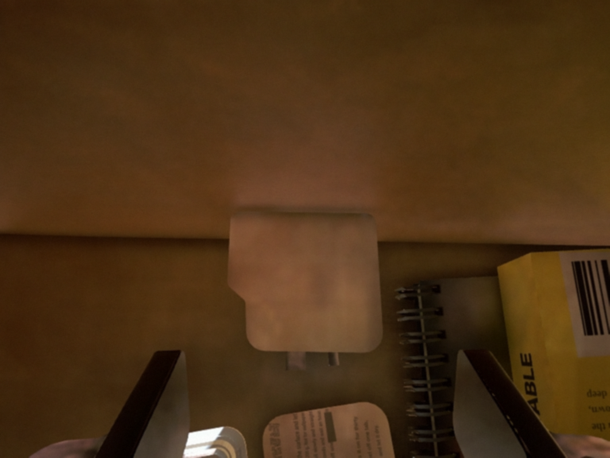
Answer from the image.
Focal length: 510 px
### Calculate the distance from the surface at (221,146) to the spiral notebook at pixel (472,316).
Roughly 12.1 cm.

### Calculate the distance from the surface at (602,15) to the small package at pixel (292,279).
Roughly 10.9 cm.

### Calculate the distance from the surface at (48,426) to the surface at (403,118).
Roughly 17.5 cm.

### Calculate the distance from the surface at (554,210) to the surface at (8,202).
Roughly 17.7 cm.

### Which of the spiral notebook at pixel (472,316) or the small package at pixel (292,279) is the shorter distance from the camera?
The small package is closer.

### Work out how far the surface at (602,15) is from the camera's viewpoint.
It's 7.4 cm away.

